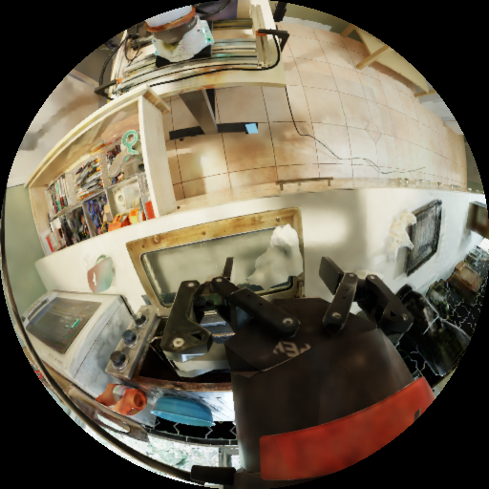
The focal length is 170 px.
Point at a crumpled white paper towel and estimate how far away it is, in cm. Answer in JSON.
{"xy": [277, 265], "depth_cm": 28.1}
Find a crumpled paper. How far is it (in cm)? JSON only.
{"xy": [404, 220], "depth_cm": 34.7}
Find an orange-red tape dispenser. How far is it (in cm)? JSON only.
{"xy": [137, 402], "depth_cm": 16.7}
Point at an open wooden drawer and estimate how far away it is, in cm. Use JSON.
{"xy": [149, 137], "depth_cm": 34.6}
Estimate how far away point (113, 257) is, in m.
0.359
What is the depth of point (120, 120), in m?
0.335
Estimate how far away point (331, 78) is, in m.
0.841
